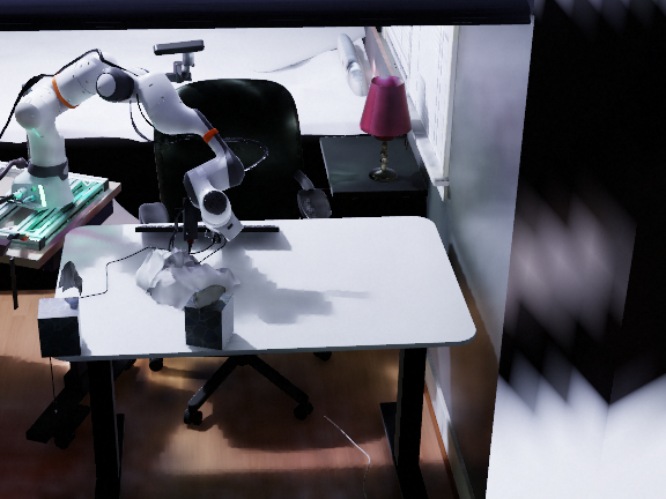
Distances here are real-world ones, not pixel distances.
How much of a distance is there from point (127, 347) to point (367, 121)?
1.449 meters

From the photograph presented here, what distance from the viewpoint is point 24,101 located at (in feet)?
12.369

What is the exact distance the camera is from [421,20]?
2.948 meters

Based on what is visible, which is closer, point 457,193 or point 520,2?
point 520,2

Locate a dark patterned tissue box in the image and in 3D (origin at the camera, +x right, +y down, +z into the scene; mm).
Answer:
(63, 319), at (-715, 185, 3249)

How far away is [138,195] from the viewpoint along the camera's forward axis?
4921 millimetres

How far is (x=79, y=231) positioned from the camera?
395.8 cm

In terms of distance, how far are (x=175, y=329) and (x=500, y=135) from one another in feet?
3.422

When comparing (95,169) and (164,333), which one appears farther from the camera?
(95,169)

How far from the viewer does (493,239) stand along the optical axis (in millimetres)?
3463

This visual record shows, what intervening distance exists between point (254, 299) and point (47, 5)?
1.121m

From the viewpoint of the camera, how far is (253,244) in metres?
3.907

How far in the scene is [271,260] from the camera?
12.512 ft

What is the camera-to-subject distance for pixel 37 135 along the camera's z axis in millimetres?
3844

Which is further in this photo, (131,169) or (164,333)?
(131,169)

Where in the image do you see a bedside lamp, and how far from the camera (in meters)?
(386, 91), 4.347 meters

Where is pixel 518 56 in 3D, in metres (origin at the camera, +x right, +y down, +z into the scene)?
(0.468, -0.489, 3.129)

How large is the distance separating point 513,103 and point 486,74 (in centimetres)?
33.1

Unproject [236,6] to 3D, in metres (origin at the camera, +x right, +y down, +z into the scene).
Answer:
(-0.227, -0.572, 2.895)

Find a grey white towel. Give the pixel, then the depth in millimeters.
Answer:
(170, 280), 3548 millimeters
